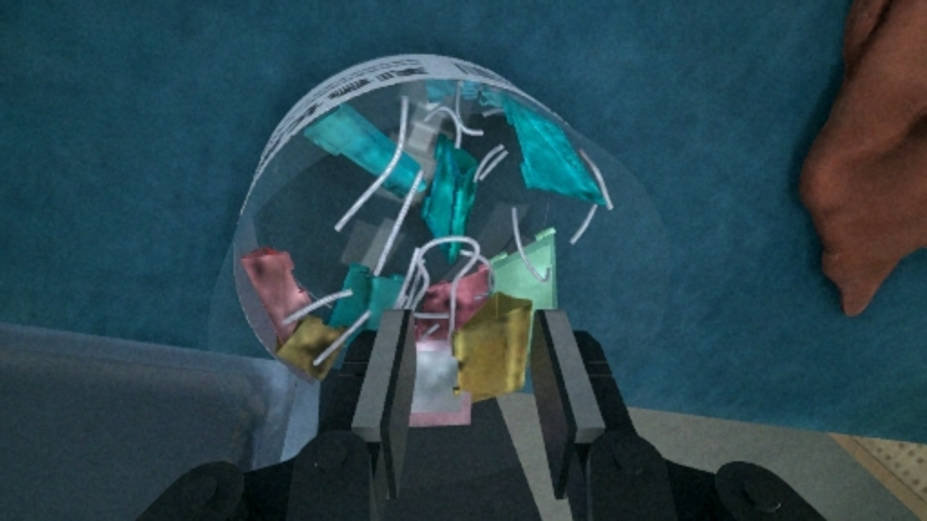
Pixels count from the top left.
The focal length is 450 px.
How far in front of the end effector tip, along its axis, is the point at (381, 303)?
[A] 0.061 m
[B] 0.040 m
=> B
In gripper-forward terms, how far away is the yellow binder clip at (506, 321) from the tips?
=> 0.014 m
Is the point at (906, 227) found on the right side of the jaws from the camera's view?
[A] No
[B] Yes
=> B
How far off are the gripper fingertips from the point at (484, 281)?
[A] 0.030 m
[B] 0.099 m
[C] 0.054 m
[D] 0.179 m
=> C
Find the left/right offset of the yellow binder clip at (506, 321) relative to the tips of the gripper.
=> right by 0.009 m
The point at (381, 303) right of the gripper?
[A] No
[B] Yes
=> A
